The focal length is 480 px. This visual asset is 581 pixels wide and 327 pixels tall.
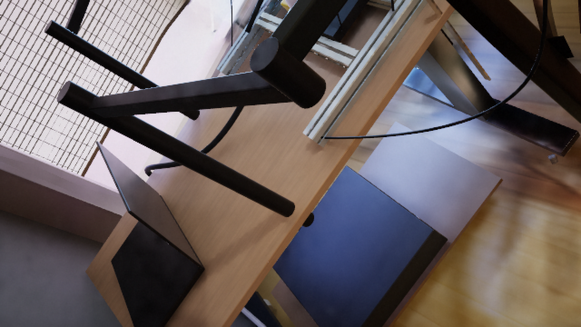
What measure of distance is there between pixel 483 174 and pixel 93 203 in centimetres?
134.6

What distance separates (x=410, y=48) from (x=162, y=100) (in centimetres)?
56.1

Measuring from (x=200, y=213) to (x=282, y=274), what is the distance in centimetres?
60.0

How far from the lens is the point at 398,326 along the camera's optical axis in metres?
1.496

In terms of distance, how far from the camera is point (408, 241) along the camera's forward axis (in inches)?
54.30

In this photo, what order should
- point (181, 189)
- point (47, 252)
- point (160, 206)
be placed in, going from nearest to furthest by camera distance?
point (160, 206), point (181, 189), point (47, 252)

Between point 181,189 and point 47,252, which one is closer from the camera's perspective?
point 181,189

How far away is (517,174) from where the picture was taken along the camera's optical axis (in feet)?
4.731

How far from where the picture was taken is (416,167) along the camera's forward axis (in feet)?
5.169

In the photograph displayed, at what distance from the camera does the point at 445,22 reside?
900 millimetres

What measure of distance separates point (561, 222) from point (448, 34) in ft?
2.860

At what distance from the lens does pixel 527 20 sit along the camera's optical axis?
580 millimetres

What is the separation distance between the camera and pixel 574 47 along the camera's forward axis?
1.489 m

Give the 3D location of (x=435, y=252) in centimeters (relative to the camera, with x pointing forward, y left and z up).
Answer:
(138.8, -42.2, -25.8)

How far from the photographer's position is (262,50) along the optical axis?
0.358 metres

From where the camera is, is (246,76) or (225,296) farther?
(225,296)

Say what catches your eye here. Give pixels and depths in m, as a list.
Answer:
- laptop (156, 242): 1.188 m

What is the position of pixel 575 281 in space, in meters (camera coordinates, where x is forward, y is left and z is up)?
(1.227, -0.733, -0.303)
